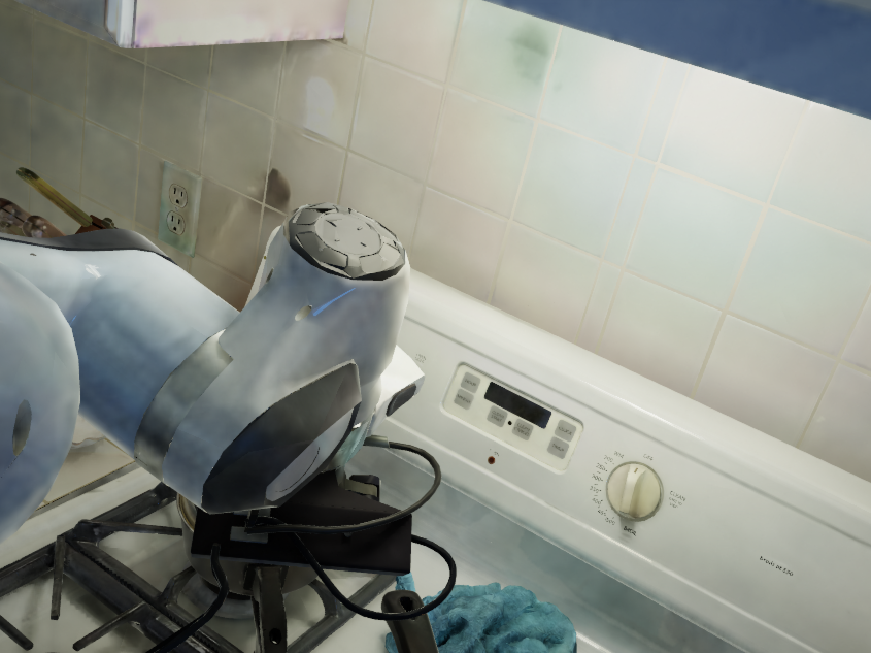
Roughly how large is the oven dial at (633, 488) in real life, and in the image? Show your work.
True size: about 5.0 cm
Opposite edges: (633, 464), (633, 518)
Size in pixels = 518 - 464 = 54 px
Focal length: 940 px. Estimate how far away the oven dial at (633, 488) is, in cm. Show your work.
Distance from the camera = focal length * true size / size in pixels = 940 * 5.0 / 54 = 87.0 cm
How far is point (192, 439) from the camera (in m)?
0.459
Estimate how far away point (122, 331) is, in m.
0.472
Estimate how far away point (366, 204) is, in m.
1.085
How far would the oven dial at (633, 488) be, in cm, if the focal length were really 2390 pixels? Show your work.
Distance from the camera = focal length * true size / size in pixels = 2390 * 5.0 / 54 = 221.3 cm
